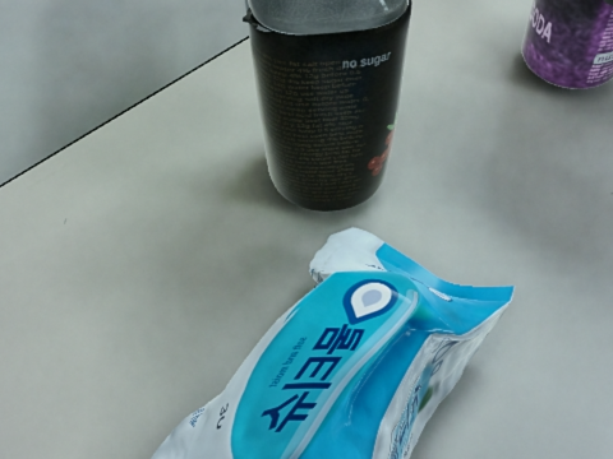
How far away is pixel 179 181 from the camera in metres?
0.411

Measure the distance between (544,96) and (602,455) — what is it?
8.09 inches

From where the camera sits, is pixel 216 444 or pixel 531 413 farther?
pixel 531 413

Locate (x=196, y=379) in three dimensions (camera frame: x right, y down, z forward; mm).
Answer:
(-48, 65, 346)

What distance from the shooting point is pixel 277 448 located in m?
0.282

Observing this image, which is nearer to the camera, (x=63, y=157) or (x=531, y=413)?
(x=531, y=413)

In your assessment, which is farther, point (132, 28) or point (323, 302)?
point (132, 28)

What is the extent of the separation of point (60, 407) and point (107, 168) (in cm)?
13.2

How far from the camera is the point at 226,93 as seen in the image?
0.448m

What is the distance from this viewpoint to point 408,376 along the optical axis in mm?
290

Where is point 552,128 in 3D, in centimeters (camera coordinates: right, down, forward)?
(13.3, -5.5, 42.6)

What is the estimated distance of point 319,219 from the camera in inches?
15.53

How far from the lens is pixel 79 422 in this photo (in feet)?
1.103

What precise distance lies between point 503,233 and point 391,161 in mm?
71

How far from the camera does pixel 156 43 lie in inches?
16.88

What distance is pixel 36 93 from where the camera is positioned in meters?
0.394

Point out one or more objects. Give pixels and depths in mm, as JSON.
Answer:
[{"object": "dark bottle", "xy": [327, 115], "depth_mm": 335}]

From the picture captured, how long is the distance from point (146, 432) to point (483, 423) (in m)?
0.141
